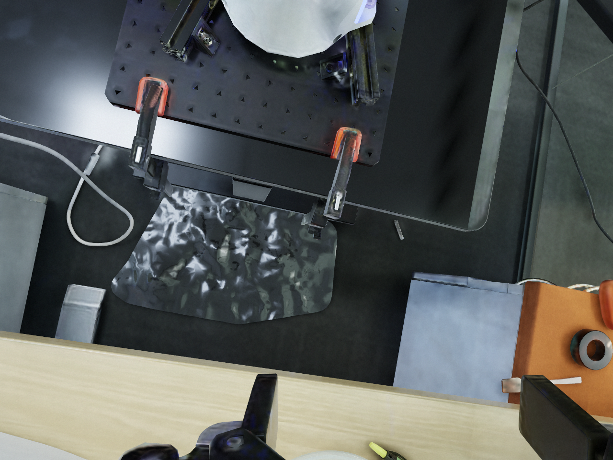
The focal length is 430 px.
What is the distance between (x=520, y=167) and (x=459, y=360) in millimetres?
741

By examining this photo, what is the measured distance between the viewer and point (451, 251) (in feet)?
4.26

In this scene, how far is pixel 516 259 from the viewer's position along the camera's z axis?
1.33 metres

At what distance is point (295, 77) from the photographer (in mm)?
479

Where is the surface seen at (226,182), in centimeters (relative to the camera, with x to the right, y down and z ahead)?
(-21.6, -12.8, 114.9)

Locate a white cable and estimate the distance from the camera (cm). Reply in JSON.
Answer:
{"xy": [92, 160], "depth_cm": 112.8}

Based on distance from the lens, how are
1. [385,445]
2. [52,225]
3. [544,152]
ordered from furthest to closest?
[544,152], [52,225], [385,445]

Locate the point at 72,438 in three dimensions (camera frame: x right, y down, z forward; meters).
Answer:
(-0.248, 0.221, 0.452)

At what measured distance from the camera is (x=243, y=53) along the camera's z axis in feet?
1.54

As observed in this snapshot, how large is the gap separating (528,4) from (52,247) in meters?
1.62

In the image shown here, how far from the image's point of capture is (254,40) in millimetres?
435

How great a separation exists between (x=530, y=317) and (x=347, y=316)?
1.901ft

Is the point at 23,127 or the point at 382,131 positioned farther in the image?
the point at 23,127

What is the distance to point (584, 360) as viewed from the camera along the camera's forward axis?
2.321 ft

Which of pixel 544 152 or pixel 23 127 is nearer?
pixel 23 127

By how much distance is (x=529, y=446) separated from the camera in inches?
21.20

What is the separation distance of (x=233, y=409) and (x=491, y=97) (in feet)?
1.59

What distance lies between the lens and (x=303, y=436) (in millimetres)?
493
